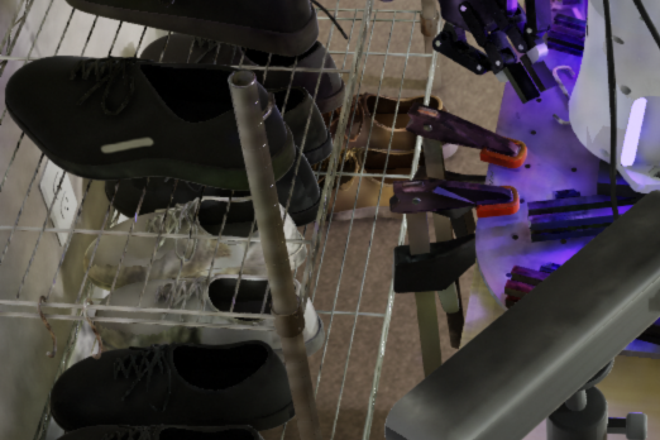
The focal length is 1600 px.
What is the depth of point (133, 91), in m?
1.57
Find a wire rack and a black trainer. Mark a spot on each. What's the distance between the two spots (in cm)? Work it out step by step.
Wire rack: at (285, 326), depth ~ 149.5 cm
Black trainer: at (197, 138), depth ~ 156.2 cm
Gap across the image ~ 19.9 cm
Depth gap = 156.2 - 149.5 = 6.7 cm
Straight-line distance = sqrt(gap across the image**2 + depth gap**2) = sqrt(19.9**2 + 6.7**2) = 21.0 cm
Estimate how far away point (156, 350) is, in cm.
187.3
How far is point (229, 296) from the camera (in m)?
2.01
